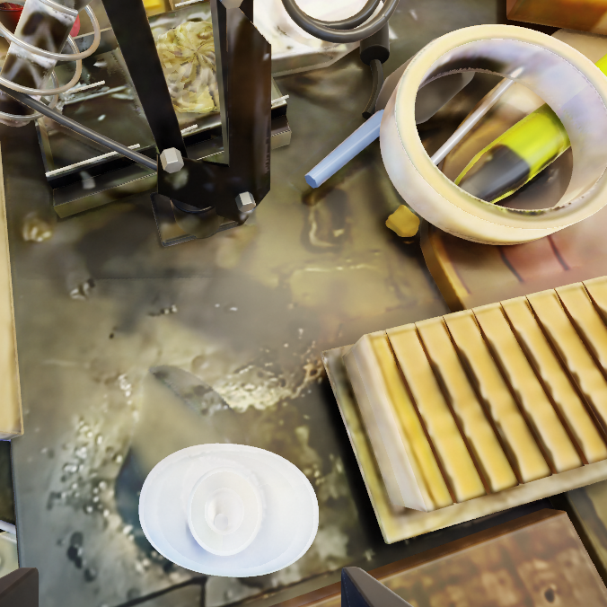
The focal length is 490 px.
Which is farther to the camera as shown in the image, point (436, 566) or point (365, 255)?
point (365, 255)

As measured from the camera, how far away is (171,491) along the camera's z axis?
0.409 feet

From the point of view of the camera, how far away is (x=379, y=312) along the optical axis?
224mm

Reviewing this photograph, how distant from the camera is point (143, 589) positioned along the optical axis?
185 mm

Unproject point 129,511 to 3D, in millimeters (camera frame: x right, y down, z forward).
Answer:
(-66, 73, 190)

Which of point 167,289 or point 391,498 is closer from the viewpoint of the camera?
point 391,498

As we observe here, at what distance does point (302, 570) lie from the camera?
0.194 meters

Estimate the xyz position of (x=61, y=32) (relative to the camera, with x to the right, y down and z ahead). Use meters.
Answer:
(-0.095, -0.106, 0.161)

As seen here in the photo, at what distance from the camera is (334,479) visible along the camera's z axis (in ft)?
0.667

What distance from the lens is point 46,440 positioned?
0.191 metres

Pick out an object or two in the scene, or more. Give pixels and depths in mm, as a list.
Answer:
- masking tape roll [562, 79]: 215 mm
- slotted wooden rack [577, 421]: 165 mm

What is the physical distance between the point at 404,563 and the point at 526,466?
60 millimetres

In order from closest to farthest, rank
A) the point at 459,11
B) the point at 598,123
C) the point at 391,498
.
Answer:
the point at 391,498 → the point at 598,123 → the point at 459,11

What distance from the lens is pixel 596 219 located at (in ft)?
0.775

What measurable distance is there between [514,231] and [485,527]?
4.23 inches

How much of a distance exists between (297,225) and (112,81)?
0.430ft

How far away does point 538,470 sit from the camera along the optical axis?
6.29 inches

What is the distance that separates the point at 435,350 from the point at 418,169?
72 mm
